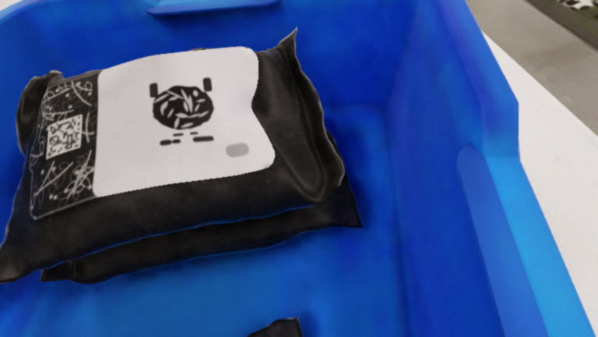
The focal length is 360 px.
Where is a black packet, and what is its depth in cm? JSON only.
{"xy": [164, 164], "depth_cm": 12.2}
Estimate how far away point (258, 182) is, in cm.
12.8
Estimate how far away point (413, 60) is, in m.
0.171
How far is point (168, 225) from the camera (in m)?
0.123
